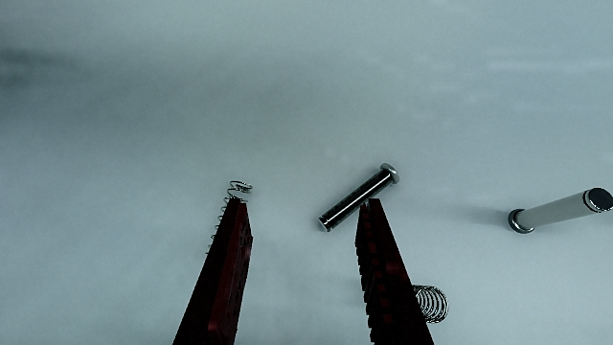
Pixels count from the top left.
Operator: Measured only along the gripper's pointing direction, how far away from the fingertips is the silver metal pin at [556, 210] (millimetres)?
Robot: Still 40 millimetres.
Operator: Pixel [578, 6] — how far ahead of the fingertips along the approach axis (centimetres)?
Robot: Approximately 21.9 centimetres.
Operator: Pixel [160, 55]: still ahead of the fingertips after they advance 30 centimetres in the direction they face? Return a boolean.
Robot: False
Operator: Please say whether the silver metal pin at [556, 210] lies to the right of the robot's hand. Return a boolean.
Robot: True
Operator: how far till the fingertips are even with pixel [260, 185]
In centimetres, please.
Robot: About 8.6 centimetres, forward only.
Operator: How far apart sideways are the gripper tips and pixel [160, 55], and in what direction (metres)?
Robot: Around 0.124 metres to the left.
